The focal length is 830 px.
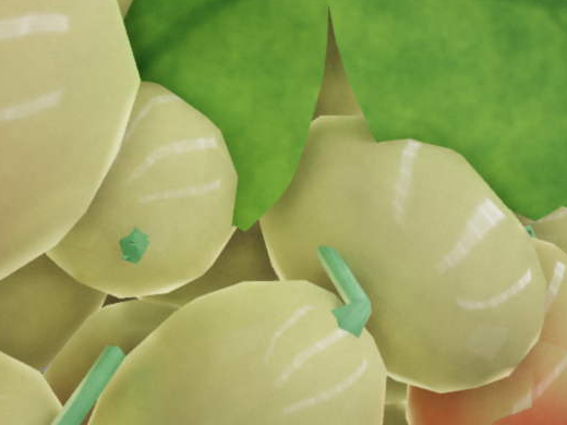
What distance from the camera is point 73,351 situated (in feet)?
0.252

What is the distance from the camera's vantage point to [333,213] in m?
0.062

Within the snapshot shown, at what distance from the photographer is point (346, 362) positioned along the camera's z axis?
54 millimetres

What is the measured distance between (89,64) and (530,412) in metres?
0.055

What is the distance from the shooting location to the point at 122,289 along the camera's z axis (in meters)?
0.062

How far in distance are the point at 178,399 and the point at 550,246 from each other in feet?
0.160

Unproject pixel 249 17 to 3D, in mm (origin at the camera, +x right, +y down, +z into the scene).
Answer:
(-3, -15, 63)

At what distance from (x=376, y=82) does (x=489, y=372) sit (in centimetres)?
2.3

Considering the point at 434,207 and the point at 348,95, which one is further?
the point at 348,95

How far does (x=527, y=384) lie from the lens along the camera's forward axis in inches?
3.01

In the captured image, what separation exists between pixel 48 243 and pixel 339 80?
0.141ft

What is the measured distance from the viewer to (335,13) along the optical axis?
0.063 m

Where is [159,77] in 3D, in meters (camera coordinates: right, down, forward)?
(-0.009, -0.010, 0.063)

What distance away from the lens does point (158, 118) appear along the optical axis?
0.061 m

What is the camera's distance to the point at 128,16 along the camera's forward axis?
6.3 cm

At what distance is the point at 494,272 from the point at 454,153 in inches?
0.44

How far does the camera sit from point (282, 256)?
0.066m

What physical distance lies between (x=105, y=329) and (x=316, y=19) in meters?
0.036

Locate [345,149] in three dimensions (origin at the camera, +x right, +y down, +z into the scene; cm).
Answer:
(0.5, -0.5, 6.5)

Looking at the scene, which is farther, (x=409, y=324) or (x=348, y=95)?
(x=348, y=95)
